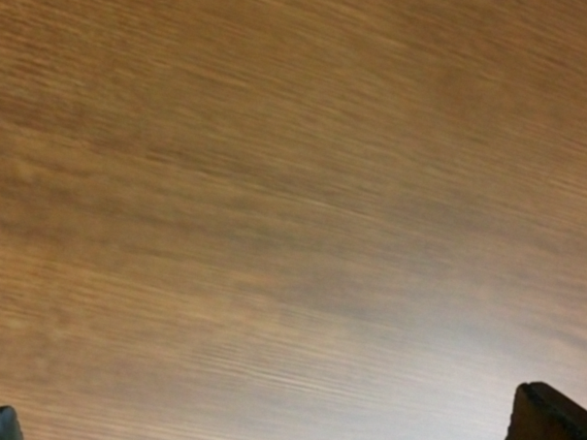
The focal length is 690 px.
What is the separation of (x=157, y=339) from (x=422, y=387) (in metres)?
0.105

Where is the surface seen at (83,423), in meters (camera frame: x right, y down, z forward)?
(-0.071, 0.069, 0.229)

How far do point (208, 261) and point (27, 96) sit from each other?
0.253 feet

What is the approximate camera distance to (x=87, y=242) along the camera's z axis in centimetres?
21.4

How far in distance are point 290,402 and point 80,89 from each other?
0.133 metres

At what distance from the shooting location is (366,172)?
0.786 feet

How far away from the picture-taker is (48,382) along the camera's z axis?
0.726 ft

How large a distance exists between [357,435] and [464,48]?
0.478 feet

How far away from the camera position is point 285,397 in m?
0.252

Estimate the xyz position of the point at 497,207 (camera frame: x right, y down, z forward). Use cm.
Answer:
(7.3, -0.4, 26.0)

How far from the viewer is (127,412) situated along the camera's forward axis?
0.233m

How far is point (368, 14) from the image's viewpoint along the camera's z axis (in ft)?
0.740

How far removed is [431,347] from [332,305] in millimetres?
46

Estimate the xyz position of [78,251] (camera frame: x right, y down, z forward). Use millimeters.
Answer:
(-68, 10, 214)

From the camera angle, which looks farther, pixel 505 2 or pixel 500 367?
pixel 500 367

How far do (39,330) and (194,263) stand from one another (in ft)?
0.178

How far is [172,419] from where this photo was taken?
23.9cm

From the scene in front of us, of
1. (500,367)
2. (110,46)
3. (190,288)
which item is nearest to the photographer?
(110,46)

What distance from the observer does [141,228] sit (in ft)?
0.717

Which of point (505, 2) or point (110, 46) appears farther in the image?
point (505, 2)

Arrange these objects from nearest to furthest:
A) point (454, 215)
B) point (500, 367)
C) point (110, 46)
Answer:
point (110, 46)
point (454, 215)
point (500, 367)

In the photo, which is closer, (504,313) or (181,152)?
(181,152)

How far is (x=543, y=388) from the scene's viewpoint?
9.3 centimetres
